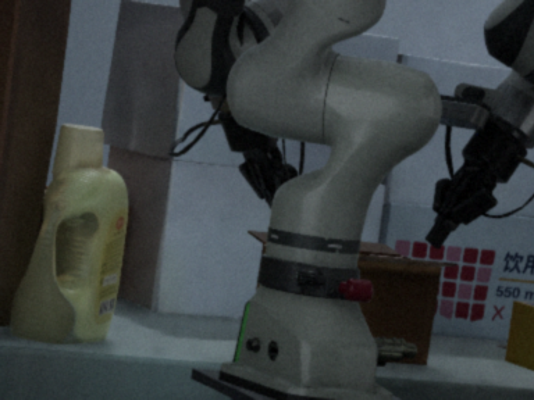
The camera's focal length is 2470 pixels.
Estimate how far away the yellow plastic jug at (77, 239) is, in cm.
308.8
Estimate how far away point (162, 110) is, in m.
3.548
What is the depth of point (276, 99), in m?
2.870
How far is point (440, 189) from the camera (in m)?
3.368
